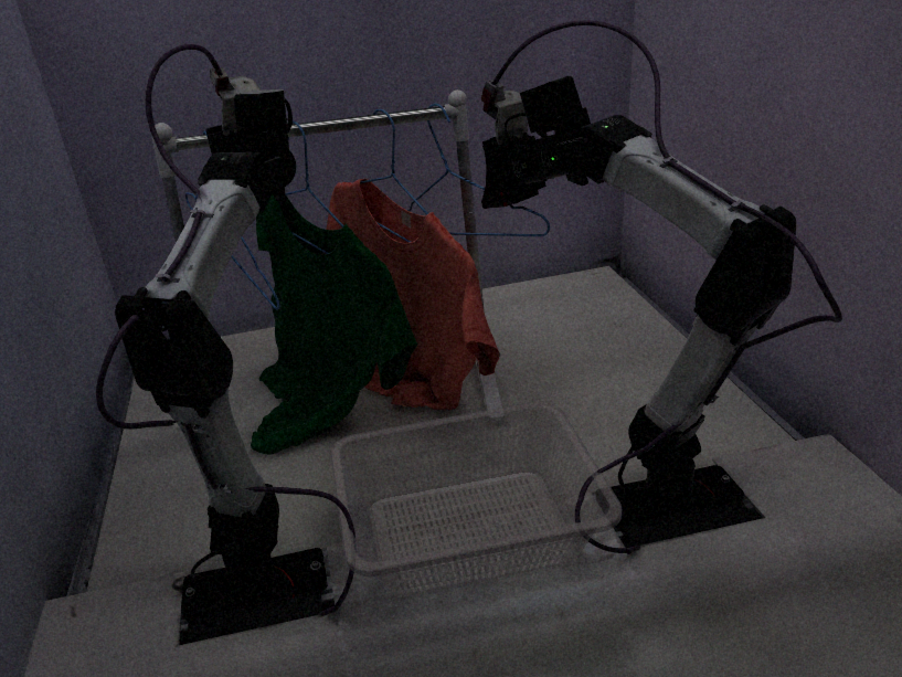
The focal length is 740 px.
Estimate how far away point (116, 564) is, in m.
1.10
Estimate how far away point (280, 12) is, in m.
1.42
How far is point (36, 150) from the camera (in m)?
1.31
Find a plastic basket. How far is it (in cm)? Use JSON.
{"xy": [362, 466], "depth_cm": 112.3}
